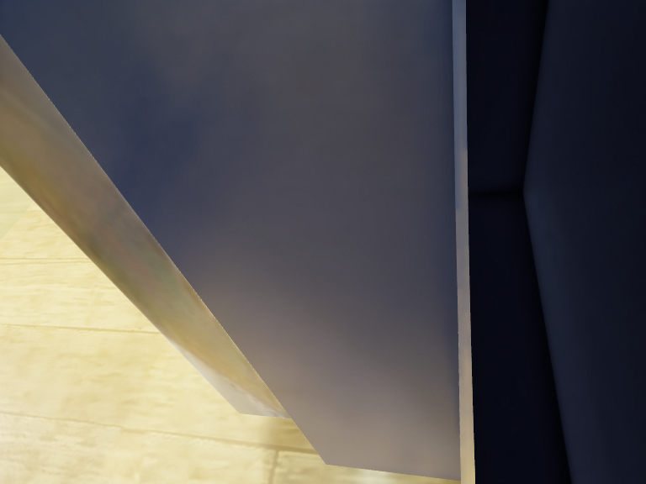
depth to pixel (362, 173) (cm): 15.7
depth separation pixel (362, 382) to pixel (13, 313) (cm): 45.9
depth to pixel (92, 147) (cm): 16.9
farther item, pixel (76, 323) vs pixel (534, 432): pixel (76, 323)
